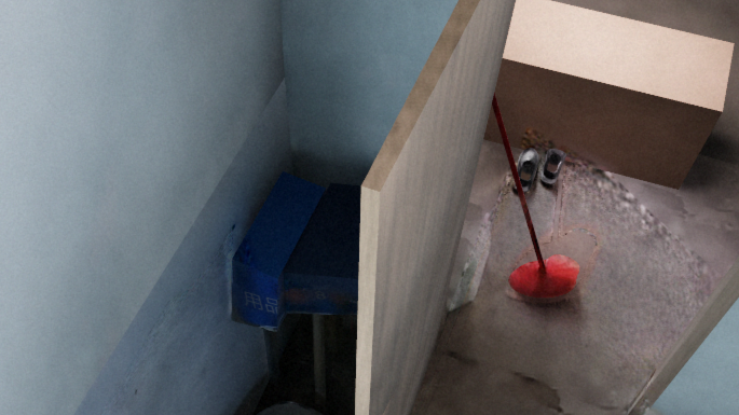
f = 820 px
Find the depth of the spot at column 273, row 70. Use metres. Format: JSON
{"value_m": 2.22}
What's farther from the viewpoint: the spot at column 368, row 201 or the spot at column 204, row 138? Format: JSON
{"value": "spot at column 204, row 138"}
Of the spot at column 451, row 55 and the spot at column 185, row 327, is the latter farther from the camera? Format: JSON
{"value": true}
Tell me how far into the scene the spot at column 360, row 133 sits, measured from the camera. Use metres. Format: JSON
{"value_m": 2.38}
